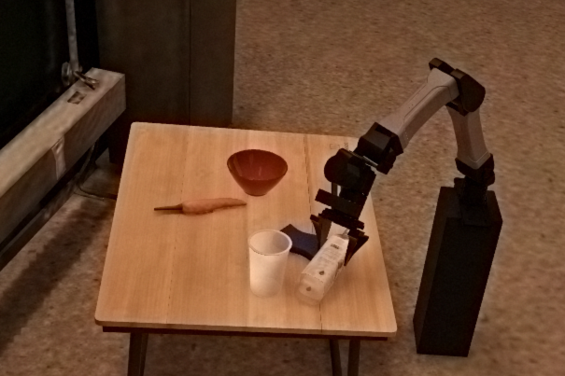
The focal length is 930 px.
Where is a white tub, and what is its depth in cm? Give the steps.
Pixel: (266, 261)
Edges: (269, 229), (269, 297)
Span in the image = 297 - 229 = 68 px
True span: about 13.9 cm
Depth = focal length * true span / span in the image = 930 * 13.9 / 68 = 190.1 cm
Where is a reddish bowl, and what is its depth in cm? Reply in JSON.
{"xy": [251, 175], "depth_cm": 226.0}
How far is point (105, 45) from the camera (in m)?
2.736
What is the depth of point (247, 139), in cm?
243.1
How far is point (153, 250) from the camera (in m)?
2.000
